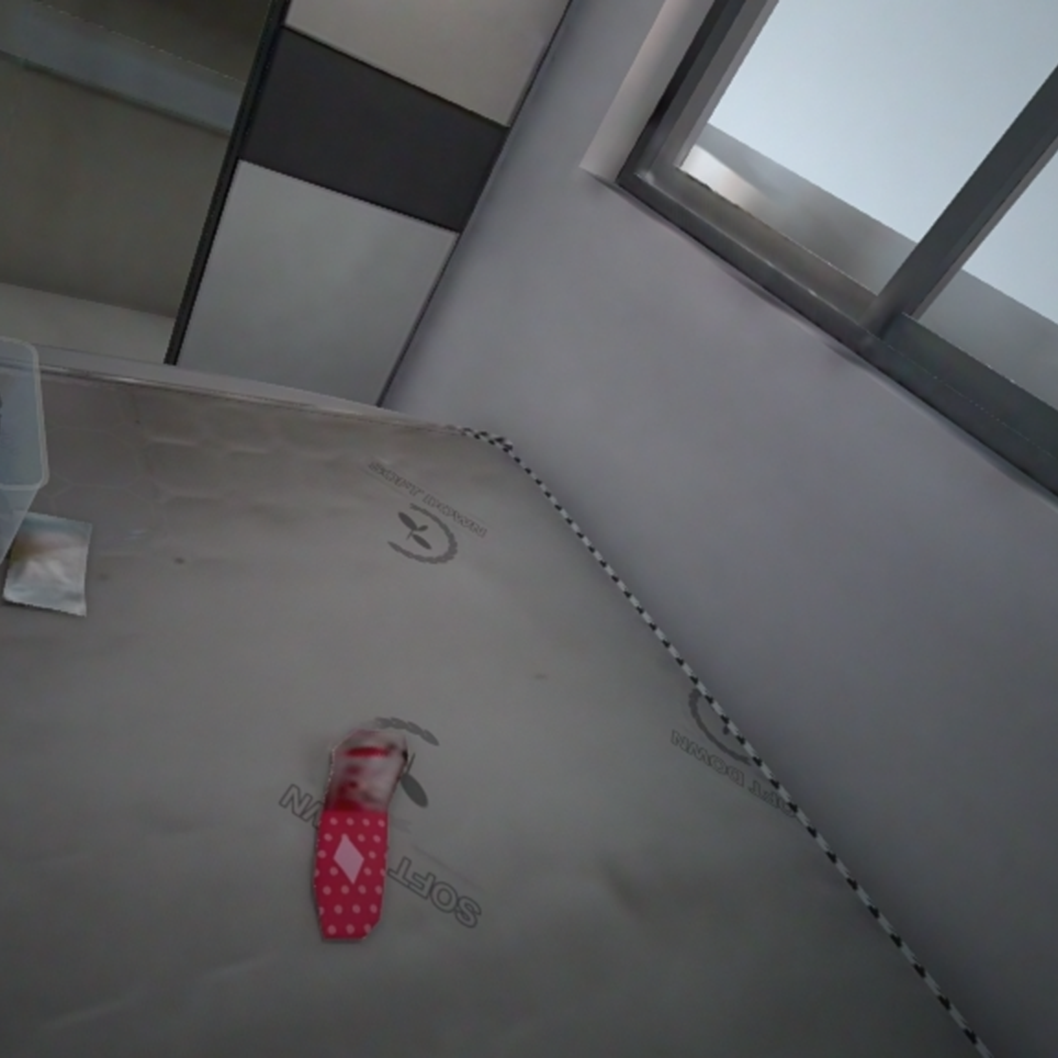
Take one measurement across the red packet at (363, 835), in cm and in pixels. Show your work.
Physical size ≈ 7.3 cm
Edges: (319, 828), (387, 840)
Apparent size = √((387 − 319)² + (840 − 828)²) = 69 px
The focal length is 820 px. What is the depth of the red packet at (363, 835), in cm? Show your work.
Depth = focal length × physical size / apparent size = 820 × 7.3 / 69 = 86.8 cm
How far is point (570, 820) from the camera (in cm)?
98.7
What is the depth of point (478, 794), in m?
0.955
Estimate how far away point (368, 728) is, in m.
0.960
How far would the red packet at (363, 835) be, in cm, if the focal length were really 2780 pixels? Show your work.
Depth = focal length × physical size / apparent size = 2780 × 7.3 / 69 = 294.1 cm
